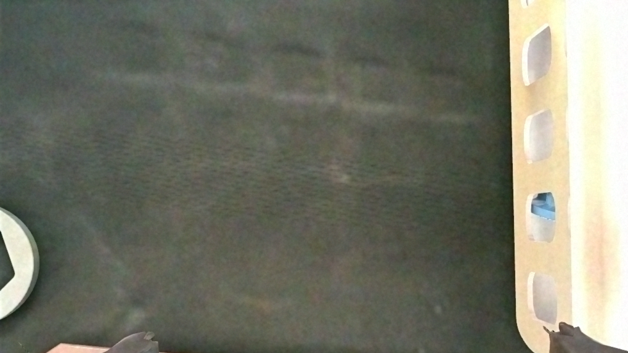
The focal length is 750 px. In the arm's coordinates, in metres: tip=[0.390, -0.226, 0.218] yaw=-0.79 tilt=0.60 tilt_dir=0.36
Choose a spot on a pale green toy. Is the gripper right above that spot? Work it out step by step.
Pale green toy: at (13, 294)
Going straight down, the gripper lands at: (262, 282)
Offset right in the image ≈ -0.072 m
Offset up in the image ≈ -0.002 m
Image right, in the arm's axes = (cos(yaw), sin(yaw)) = (cos(-0.79), sin(-0.79)) = (0.704, -0.710)
Image up, in the arm's axes = (-sin(yaw), cos(yaw)) = (0.710, 0.704)
Move = offset right · image right + offset up · image up = -0.072 · (0.704, -0.710) + (-0.002) · (0.710, 0.704) = (-0.052, 0.050) m
Target = tip + move = (0.390, -0.226) + (-0.052, 0.050) = (0.338, -0.176) m
Length of the move = √((-0.052)² + 0.050²) = 0.072 m
Lined up (within 0.02 m)? 0.072 ≥ 0.02, so no
